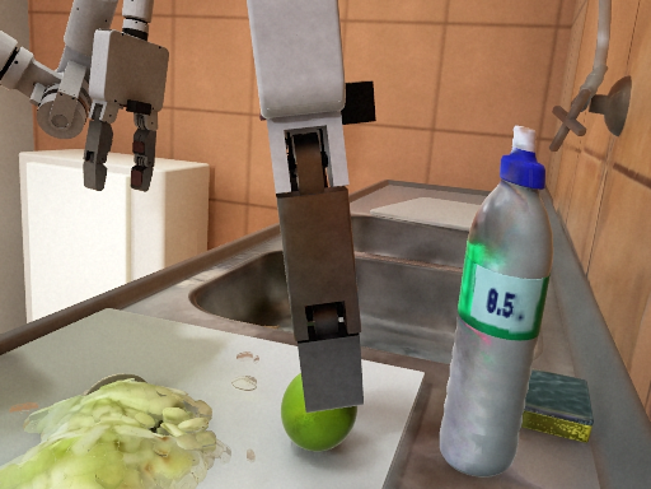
1. If I drew a straight line from point <584, 231> to the wall tap handle located at <565, 130>, how long would it be?
approximately 21.0 cm
2. The wall tap handle located at <565, 130>: how much farther than the plastic bottle located at <501, 224>?
approximately 27.2 cm
3. please estimate depth for point <431, 78>
approximately 190.0 cm
4. Is point <112, 282> in excess of 110 cm from the lens? Reply YES or NO.
YES
5. From the camera's viewpoint, is point <552, 282> closer in than point <394, 208>? Reply YES or NO.
YES
